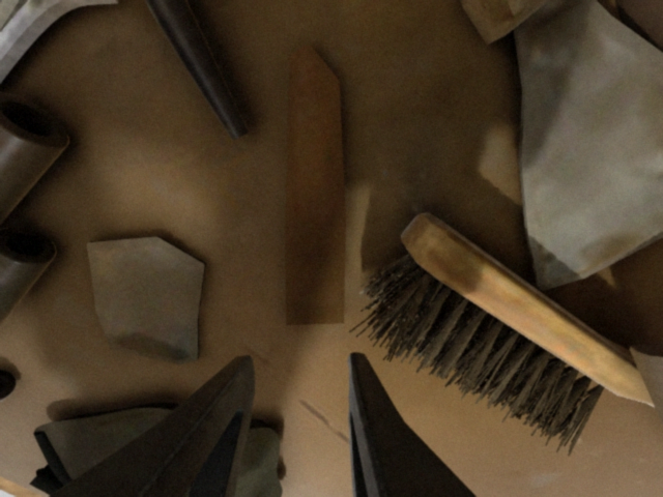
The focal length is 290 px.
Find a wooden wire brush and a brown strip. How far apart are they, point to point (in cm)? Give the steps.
Wooden wire brush: at (508, 362), depth ≈ 10.6 cm
Brown strip: at (321, 297), depth ≈ 11.9 cm
Gap across the image ≈ 7.2 cm
Depth gap = 11.9 - 10.6 = 1.3 cm
Total distance = √(gap across the image² + depth gap²) = √(7.2² + 1.3²) = 7.3 cm
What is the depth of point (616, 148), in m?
0.091
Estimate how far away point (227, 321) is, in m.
0.128
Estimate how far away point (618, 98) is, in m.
0.085
